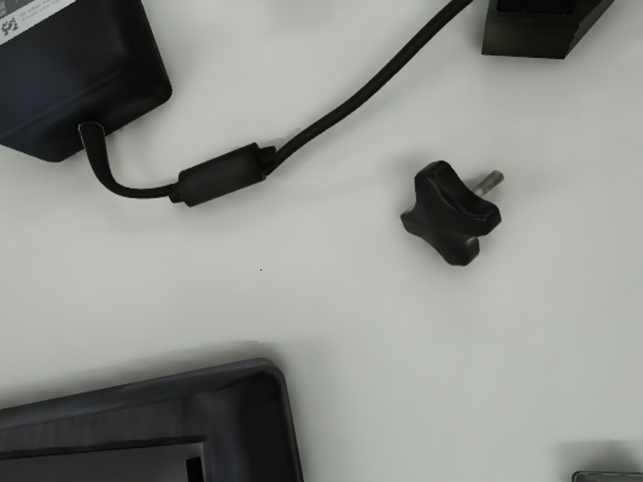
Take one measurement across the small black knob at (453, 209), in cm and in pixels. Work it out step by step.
True span ≈ 3.0 cm
Endpoints: (416, 196), (496, 226)
Apparent span = √((496 - 416)² + (226 - 196)²) = 85 px
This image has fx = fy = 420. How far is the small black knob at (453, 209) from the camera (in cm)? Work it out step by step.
Depth = focal length · true span / apparent span = 420 · 3.0 / 85 = 14.8 cm
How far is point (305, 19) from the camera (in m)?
0.216
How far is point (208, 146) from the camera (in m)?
0.215
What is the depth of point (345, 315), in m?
0.180
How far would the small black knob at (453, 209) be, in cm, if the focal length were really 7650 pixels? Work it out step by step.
Depth = focal length · true span / apparent span = 7650 · 3.0 / 85 = 270.0 cm
